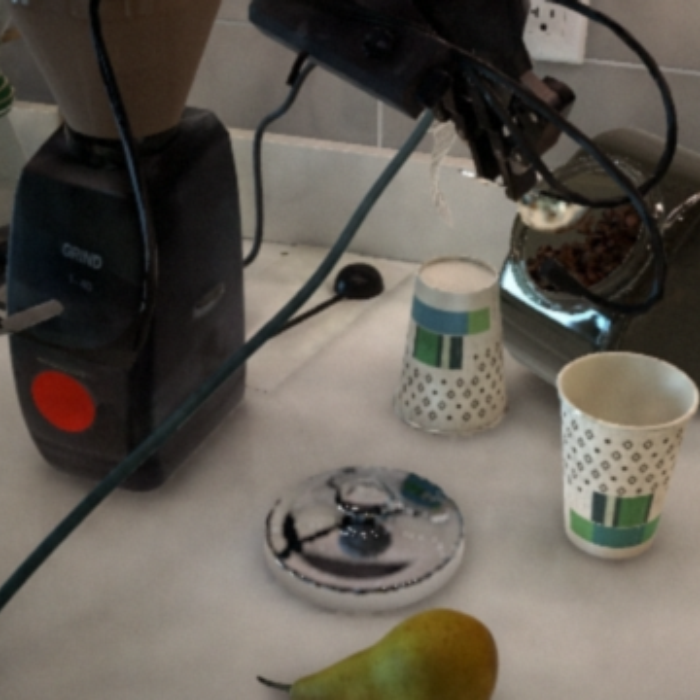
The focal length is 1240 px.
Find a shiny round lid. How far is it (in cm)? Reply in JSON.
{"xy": [329, 560], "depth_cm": 76.8}
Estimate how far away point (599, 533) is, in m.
0.796
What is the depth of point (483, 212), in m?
1.113
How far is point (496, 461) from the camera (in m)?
0.894
